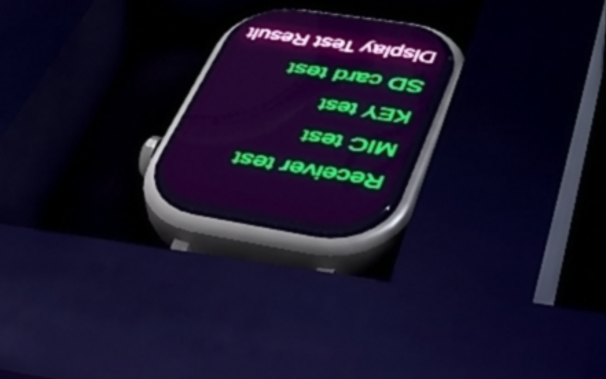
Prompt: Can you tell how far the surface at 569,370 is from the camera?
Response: 15.4 centimeters

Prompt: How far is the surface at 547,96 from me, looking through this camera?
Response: 18.7 centimeters

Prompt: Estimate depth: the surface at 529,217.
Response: 17.0 centimeters

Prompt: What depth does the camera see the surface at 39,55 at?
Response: 20.4 centimeters

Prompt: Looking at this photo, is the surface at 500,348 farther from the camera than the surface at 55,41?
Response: no

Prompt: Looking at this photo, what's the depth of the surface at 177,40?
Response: 22.9 centimeters

